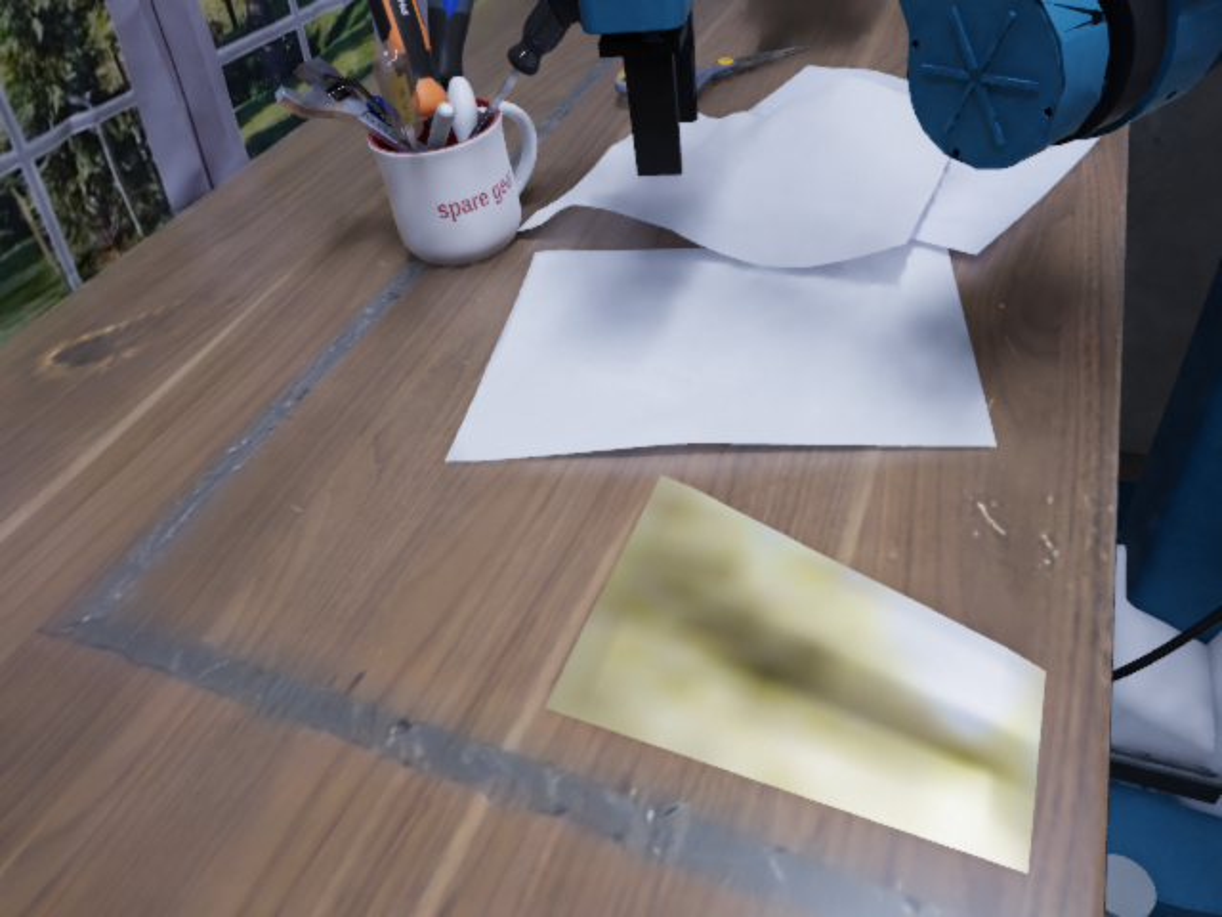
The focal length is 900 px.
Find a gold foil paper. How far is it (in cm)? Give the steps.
Location: (764, 625)
Edge pixels: (603, 591), (1038, 741)
Size in the image = sqrt((1038 - 603)^2 + (741 - 591)^2) = 460 px
True size: about 18.7 cm
Depth = focal length * true size / size in the image = 900 * 18.7 / 460 = 36.6 cm
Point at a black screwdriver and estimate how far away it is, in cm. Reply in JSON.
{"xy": [535, 42], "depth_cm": 59.4}
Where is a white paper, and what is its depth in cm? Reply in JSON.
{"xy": [841, 172], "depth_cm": 65.5}
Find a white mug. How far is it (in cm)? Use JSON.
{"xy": [466, 214], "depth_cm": 62.9}
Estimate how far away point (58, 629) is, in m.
0.451
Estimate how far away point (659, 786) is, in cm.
34.9
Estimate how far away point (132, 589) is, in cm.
46.5
